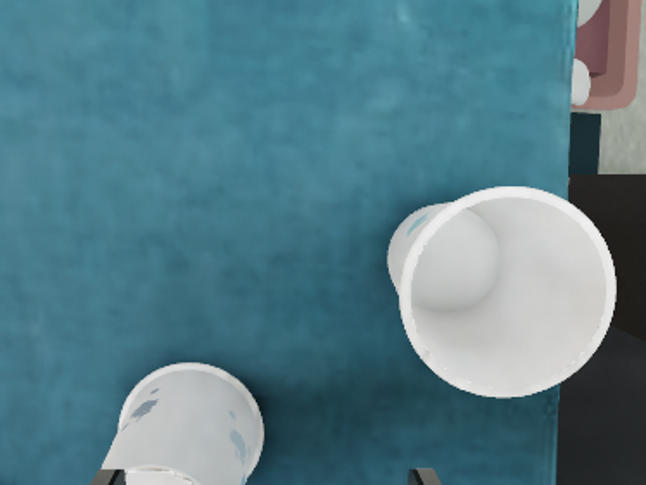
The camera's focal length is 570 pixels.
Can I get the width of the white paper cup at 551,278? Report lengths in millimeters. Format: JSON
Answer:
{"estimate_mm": 73}
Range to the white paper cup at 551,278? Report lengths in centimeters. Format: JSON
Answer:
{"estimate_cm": 22.8}
